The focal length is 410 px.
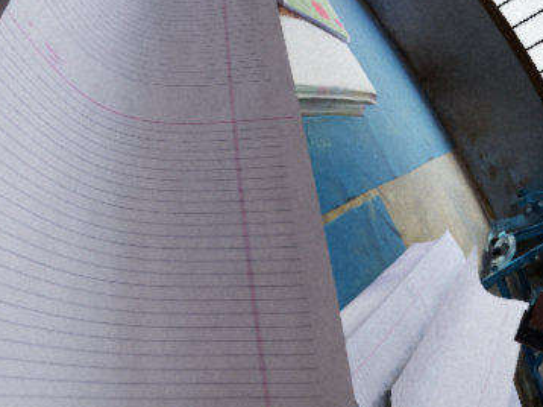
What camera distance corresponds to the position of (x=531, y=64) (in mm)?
1496

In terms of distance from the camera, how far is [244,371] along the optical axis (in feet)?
0.70

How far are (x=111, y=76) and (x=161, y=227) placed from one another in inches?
4.80

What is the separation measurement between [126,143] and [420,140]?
1.33 meters

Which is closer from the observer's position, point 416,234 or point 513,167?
point 416,234

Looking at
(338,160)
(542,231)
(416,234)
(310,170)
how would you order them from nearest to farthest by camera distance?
(310,170) < (338,160) < (416,234) < (542,231)

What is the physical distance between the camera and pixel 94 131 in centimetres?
24.6

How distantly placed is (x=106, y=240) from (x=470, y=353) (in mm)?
713

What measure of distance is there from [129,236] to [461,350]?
684 mm

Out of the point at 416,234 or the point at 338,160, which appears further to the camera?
the point at 416,234

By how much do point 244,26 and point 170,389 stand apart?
0.29 metres

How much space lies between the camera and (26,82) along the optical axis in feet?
0.63

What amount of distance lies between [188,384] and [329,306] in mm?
90

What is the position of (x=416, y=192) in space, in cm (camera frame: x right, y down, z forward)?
(41.8, -3.8, 114.8)

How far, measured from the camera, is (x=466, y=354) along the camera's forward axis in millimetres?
681

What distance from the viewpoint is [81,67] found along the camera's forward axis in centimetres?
25.0

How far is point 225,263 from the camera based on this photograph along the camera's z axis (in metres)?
0.24

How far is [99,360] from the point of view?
0.19m

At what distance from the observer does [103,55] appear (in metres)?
0.28

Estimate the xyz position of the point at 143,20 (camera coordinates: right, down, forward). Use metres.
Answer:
(-0.111, -0.163, 0.329)

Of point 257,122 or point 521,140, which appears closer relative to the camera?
point 257,122

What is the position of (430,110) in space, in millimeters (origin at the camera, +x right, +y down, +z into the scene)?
(710, -432, 1749)

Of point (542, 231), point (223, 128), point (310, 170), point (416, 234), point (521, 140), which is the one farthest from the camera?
point (521, 140)
